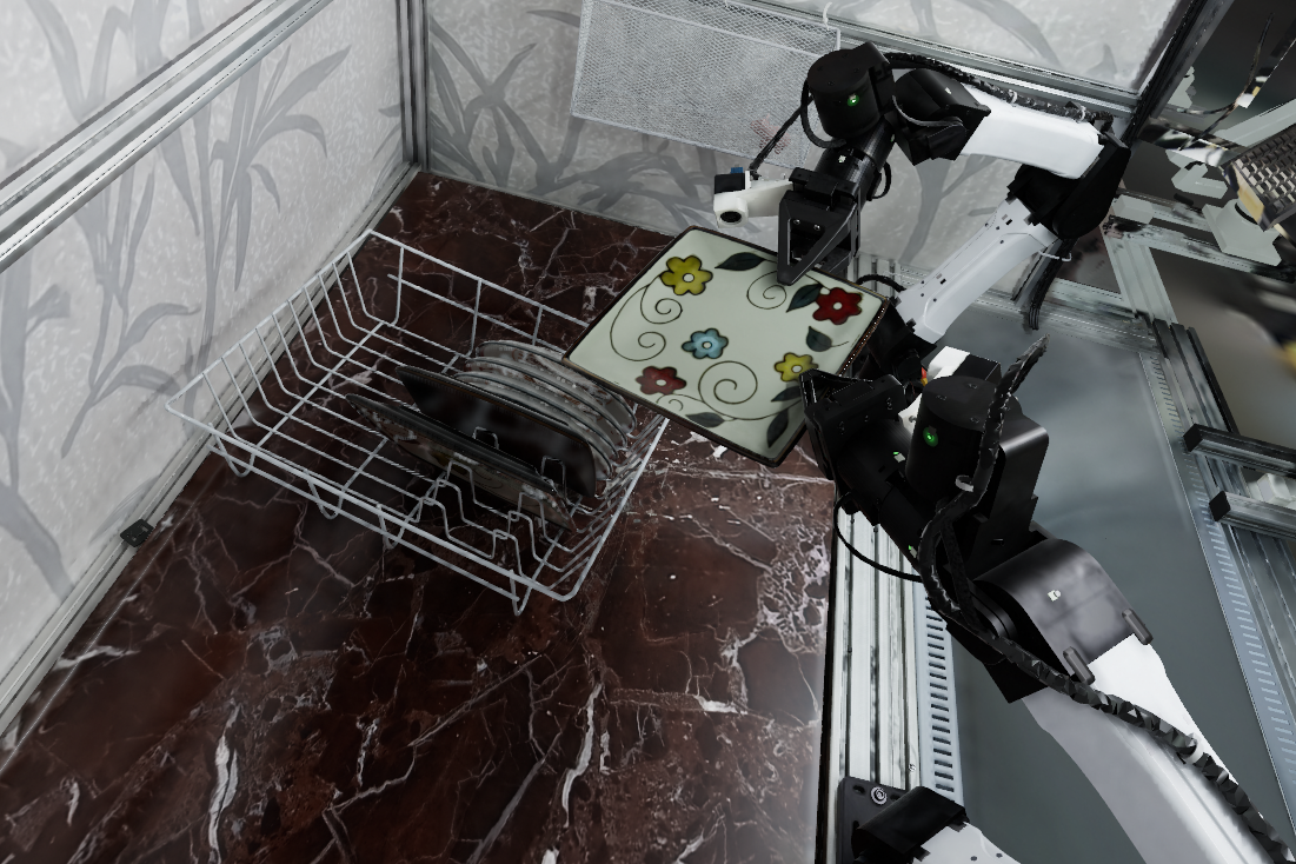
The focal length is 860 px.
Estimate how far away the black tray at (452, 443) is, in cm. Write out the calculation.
Physical size ≈ 22.0 cm
Edges: (348, 402), (564, 505)
Size in the image = √((564 − 348)² + (505 − 402)²) = 239 px
Depth = focal length × physical size ÷ size in the image = 860 × 22.0 ÷ 239 = 79.2 cm
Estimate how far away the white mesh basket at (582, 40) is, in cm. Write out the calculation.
Physical size ≈ 29.3 cm
Edges: (579, 31), (799, 83)
Size in the image = √((799 − 579)² + (83 − 31)²) = 226 px
Depth = focal length × physical size ÷ size in the image = 860 × 29.3 ÷ 226 = 111.5 cm
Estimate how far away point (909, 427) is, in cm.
61.1
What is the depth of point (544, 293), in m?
1.215
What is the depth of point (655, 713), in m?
0.822
